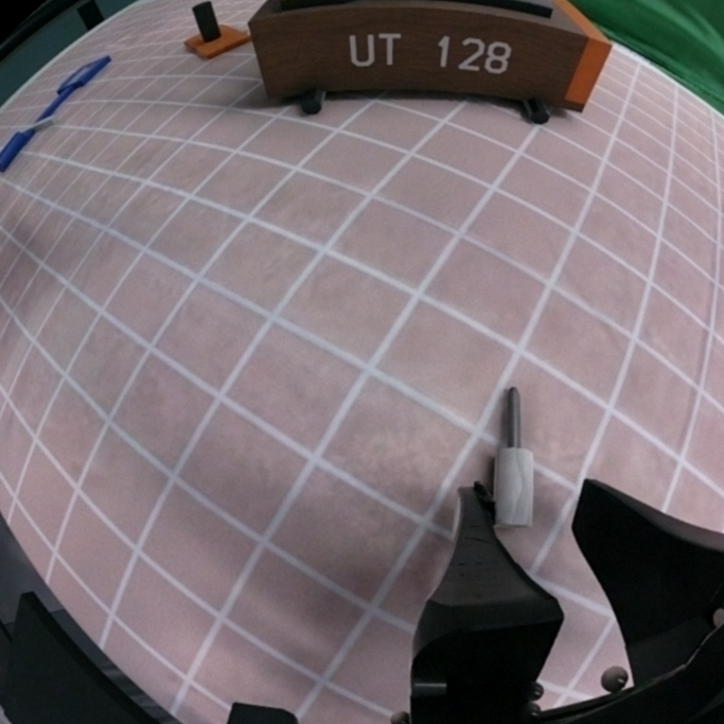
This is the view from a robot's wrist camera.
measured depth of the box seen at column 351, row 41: 16.5cm
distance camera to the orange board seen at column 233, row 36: 26.1cm
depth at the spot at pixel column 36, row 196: 22.4cm
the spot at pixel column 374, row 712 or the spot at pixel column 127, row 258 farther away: the spot at pixel column 127, row 258
